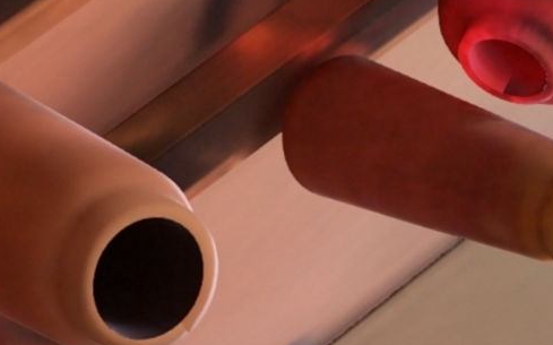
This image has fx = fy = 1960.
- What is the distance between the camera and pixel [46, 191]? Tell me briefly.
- It's 12.2 inches away.
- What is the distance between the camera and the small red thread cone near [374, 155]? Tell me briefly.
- It's 19.3 inches away.
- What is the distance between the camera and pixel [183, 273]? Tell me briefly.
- It's 12.5 inches away.
